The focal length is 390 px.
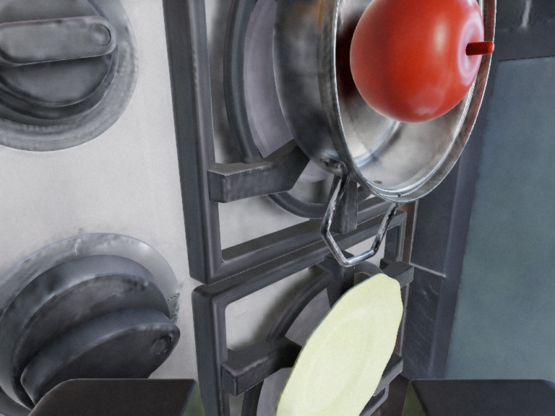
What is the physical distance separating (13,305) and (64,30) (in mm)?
68

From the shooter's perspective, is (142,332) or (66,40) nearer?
(66,40)

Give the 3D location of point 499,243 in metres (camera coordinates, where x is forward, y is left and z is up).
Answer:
(0.205, -0.118, -0.019)

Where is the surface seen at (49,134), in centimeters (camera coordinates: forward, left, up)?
(9.6, 5.7, 1.8)

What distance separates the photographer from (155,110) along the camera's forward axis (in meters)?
0.12

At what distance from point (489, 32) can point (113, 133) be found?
14.5 centimetres

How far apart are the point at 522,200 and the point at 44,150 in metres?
0.20

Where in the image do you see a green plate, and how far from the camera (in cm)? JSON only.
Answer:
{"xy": [344, 380], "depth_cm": 19.5}

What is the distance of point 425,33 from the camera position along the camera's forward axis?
110 millimetres

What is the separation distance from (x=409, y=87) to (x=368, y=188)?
0.110ft

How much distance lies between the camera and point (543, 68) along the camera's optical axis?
174 millimetres

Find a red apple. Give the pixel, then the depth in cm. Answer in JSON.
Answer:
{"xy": [422, 61], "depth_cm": 11.3}

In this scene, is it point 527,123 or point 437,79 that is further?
point 527,123

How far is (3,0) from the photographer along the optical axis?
0.07 m

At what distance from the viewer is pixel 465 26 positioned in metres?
0.11

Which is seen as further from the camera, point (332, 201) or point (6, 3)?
point (332, 201)

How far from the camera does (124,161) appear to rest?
0.11 metres

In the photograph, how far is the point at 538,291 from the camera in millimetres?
193

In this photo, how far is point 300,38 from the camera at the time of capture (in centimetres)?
10.4
